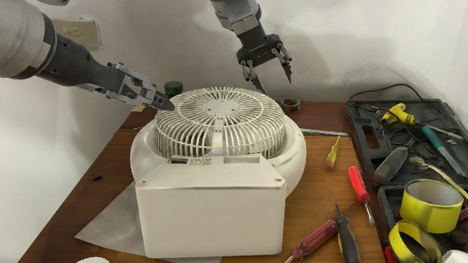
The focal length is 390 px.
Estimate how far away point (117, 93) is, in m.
0.427
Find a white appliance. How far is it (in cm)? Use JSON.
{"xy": [217, 212], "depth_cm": 48.8}
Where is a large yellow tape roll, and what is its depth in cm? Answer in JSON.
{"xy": [424, 193], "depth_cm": 64.6}
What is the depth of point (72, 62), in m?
0.392
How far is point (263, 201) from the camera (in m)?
0.486
